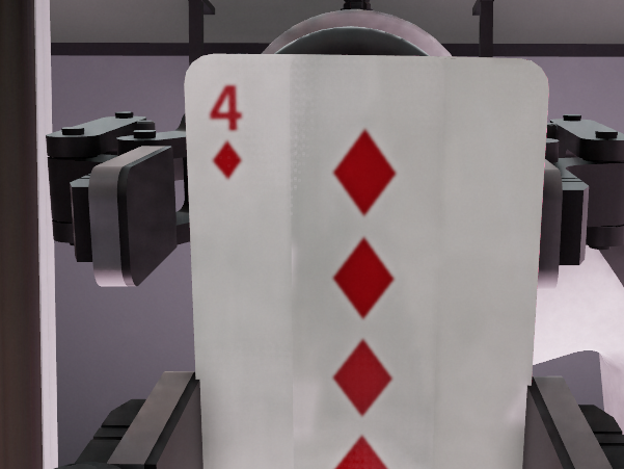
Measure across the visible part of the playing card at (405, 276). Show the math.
True size: about 5.5 cm
Edge pixels: (192, 276), (537, 276)
Size in the image = 537 - 192 = 345 px
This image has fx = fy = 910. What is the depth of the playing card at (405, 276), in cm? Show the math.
Distance = focal length * true size / size in the image = 910 * 5.5 / 345 = 14.5 cm
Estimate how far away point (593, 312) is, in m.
0.394
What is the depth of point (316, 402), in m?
0.154
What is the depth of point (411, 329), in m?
0.151
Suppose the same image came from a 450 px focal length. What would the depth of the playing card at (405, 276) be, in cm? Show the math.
Distance = focal length * true size / size in the image = 450 * 5.5 / 345 = 7.2 cm
